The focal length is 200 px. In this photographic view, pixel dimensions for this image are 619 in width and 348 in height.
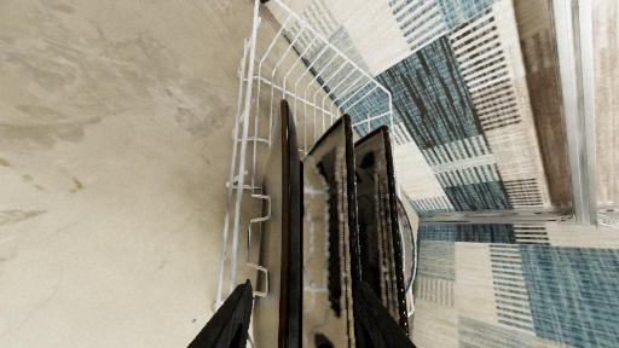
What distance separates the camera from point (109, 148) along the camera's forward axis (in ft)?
0.701

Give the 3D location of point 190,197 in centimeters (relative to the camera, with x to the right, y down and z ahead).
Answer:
(-15.4, 3.1, 25.5)

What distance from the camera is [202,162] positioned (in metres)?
0.273

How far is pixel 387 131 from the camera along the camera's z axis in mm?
172

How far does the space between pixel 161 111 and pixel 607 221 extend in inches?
35.91

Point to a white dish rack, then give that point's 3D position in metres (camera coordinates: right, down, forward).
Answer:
[248,99], at (-0.064, -0.078, 0.207)

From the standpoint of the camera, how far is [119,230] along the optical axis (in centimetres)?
20.7

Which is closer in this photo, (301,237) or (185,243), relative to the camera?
(301,237)

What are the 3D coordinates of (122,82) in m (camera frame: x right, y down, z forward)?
(-0.219, -0.107, 0.231)

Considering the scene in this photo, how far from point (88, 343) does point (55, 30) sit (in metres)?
0.310

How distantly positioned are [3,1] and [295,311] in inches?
14.63

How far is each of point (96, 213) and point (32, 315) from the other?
0.087 m

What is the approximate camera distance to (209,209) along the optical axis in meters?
0.268

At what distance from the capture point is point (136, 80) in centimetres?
24.0

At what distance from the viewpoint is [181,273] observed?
23.5 cm

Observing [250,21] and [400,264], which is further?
[250,21]

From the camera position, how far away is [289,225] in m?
0.096

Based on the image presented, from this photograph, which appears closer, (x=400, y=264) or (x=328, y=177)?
(x=400, y=264)
